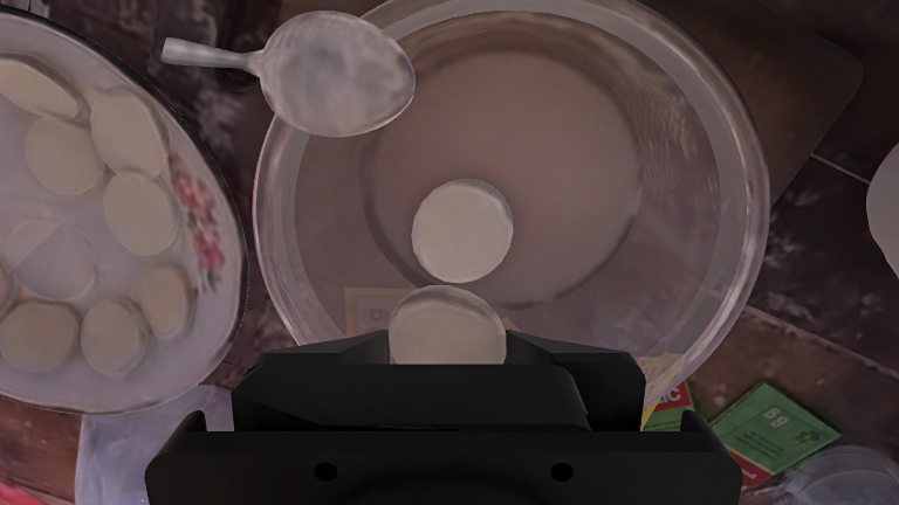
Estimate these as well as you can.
The sideways correction needed to align the end effector with the green seasoning sachet at [755, 427] is 18.9 centimeters to the right.
To be in line with the slice at [52, 343], the fingertips should slide 22.8 centimeters to the left.
Moving straight along its axis, the tool tip reaches the level of the green seasoning sachet at [755, 427] after 11.6 centimeters.
Counting only the direction the gripper points, the slice at [52, 343] is ahead of the jaw tips by 11.3 centimeters.
